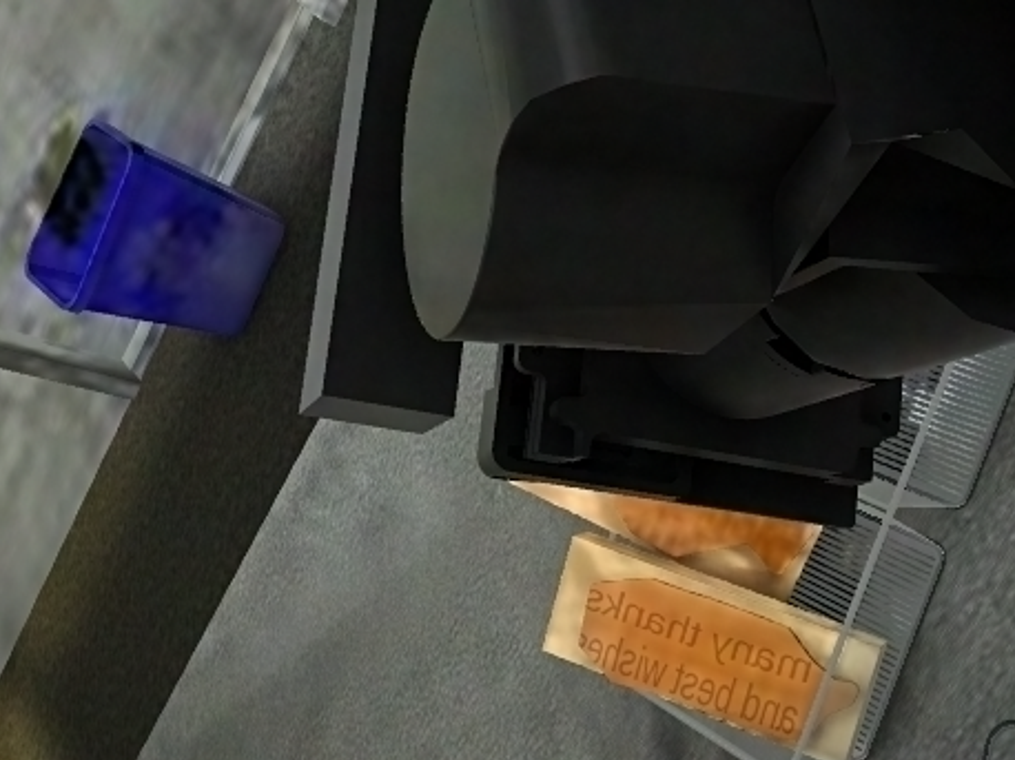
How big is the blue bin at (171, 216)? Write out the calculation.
Physical span: about 36.2 cm
Edges: (51, 200), (259, 294)
Span in the image = sqrt((259 - 51)^2 + (294 - 200)^2) = 228 px
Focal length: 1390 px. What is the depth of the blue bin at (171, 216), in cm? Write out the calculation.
Depth = focal length * physical span / span in the image = 1390 * 36.2 / 228 = 220.7 cm
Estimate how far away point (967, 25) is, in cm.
21.5
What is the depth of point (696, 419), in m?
0.321
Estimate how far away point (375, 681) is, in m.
0.781
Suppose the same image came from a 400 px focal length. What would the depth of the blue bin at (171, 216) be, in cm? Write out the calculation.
Depth = focal length * physical span / span in the image = 400 * 36.2 / 228 = 63.5 cm
